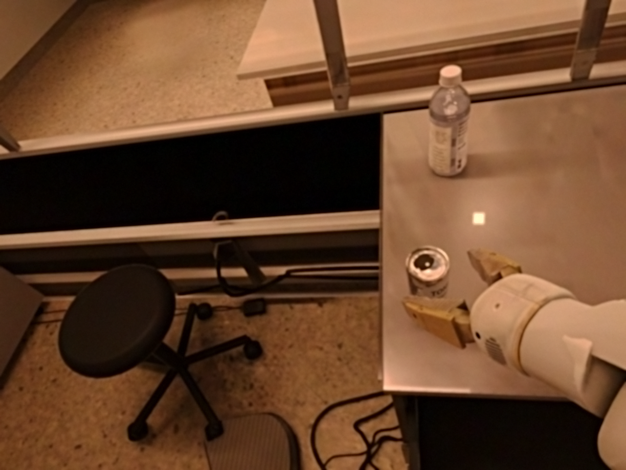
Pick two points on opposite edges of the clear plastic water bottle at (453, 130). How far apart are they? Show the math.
True size ≈ 6.2 cm
Endpoints: (430, 130), (468, 130)
Apparent size = 468 - 430 = 38 px
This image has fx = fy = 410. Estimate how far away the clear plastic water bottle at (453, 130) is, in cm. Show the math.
Distance from the camera = focal length × true size / apparent size = 410 × 6.2 / 38 = 66.9 cm
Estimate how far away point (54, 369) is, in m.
1.703
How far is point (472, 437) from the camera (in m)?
0.716
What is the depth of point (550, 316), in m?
0.346
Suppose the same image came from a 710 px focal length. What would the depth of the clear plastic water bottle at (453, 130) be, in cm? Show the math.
Distance from the camera = focal length × true size / apparent size = 710 × 6.2 / 38 = 115.8 cm
